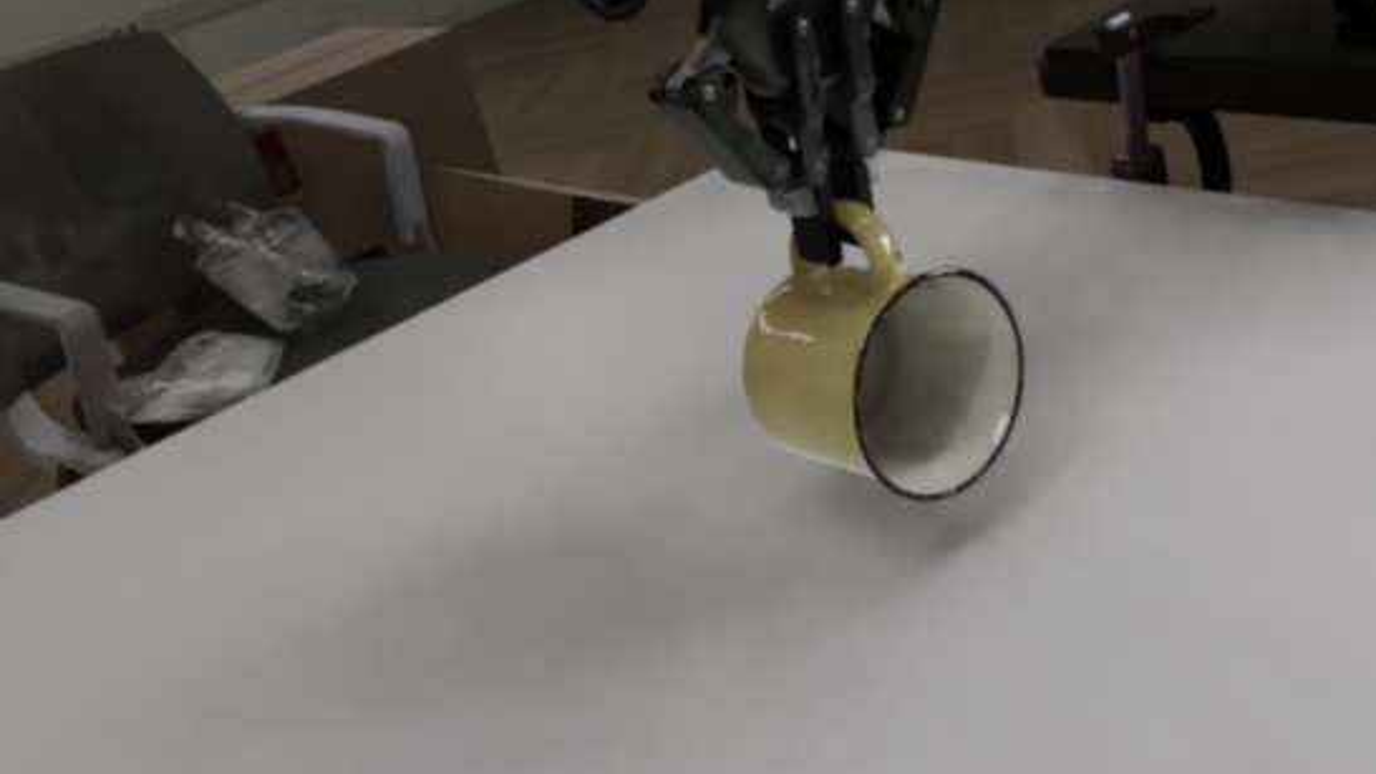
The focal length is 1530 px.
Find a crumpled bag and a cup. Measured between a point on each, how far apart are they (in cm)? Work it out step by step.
Crumpled bag: pixel (258, 276), depth ~ 191.0 cm
Cup: pixel (921, 402), depth ~ 68.8 cm
Offset across the image ~ 74.9 cm
Depth offset = 191.0 - 68.8 = 122.2 cm
Straight-line distance = sqrt(offset across the image**2 + depth offset**2) = sqrt(74.9**2 + 122.2**2) = 143.3 cm
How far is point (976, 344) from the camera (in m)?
0.660
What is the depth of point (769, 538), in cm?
70.1
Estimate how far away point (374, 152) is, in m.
2.431
